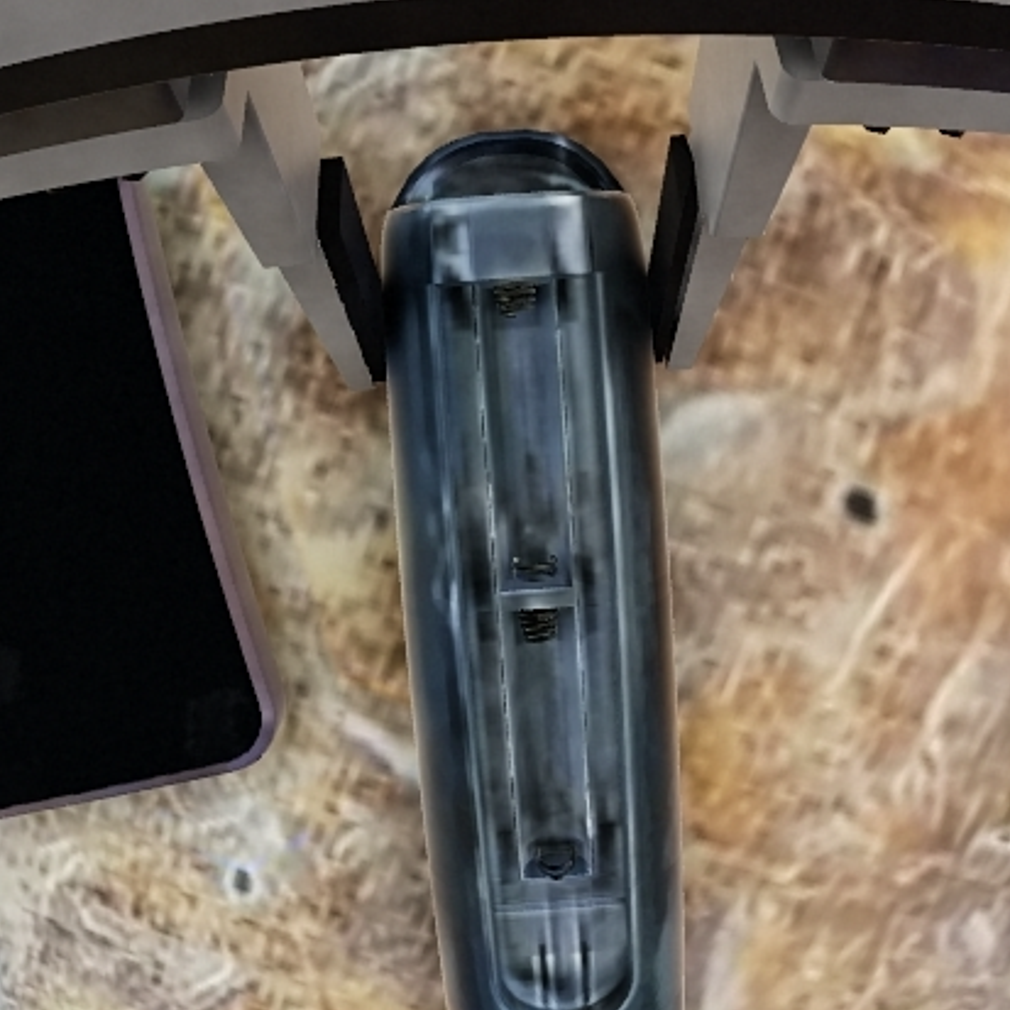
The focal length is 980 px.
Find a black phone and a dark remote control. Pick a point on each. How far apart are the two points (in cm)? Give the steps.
Black phone: at (37, 382), depth ≈ 15.3 cm
Dark remote control: at (566, 480), depth ≈ 14.9 cm
Difference in the image plane ≈ 9.2 cm
Depth difference = 15.3 − 14.9 = 0.4 cm
Straight-line distance = √(difference in the image plane² + depth difference²) = √(9.2² + 0.4²) = 9.2 cm
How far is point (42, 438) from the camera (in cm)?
15.4
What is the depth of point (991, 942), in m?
0.187
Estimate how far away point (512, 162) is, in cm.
15.6
